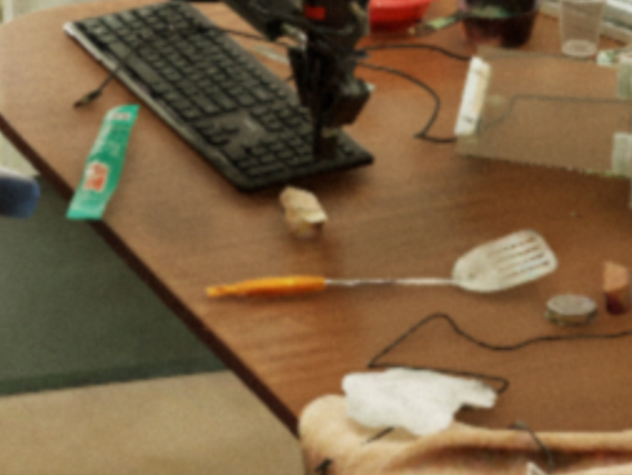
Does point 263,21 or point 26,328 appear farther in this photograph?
point 26,328

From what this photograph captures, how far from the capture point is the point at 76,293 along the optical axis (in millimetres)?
4771

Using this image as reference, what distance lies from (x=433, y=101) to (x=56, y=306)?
1379 millimetres

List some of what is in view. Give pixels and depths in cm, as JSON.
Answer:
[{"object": "long green package", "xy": [98, 166], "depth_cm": 326.7}]

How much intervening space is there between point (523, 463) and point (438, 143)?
696 mm

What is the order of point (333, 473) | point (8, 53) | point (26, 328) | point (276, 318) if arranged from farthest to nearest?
point (26, 328), point (8, 53), point (276, 318), point (333, 473)

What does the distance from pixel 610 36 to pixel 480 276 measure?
24.92 inches

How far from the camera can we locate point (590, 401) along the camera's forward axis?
2.876m

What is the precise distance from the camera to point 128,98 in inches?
135.60

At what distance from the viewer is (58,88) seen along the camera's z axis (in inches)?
136.34

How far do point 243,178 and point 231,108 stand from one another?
155 mm

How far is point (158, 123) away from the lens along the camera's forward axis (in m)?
3.388

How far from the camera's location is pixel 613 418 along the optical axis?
284.8cm

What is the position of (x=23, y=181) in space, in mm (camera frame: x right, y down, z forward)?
(-199, -38, 2349)

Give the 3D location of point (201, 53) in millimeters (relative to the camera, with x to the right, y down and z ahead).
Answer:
(-117, -187, 3507)

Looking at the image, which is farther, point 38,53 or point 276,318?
point 38,53

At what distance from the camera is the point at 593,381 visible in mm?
2909

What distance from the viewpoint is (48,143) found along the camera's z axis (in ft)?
10.945
